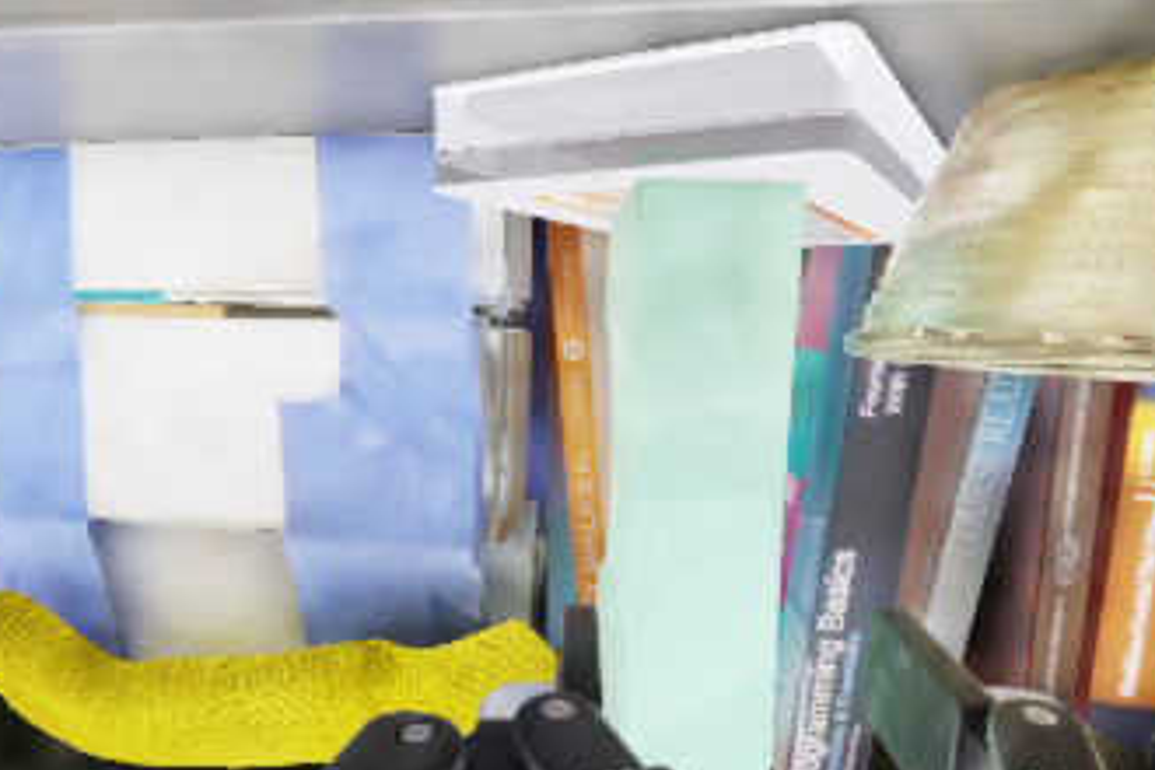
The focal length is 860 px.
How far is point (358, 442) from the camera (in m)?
0.267
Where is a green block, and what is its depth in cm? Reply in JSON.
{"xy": [712, 558], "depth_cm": 19.8}
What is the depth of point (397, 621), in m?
0.281
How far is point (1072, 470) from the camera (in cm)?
32.9
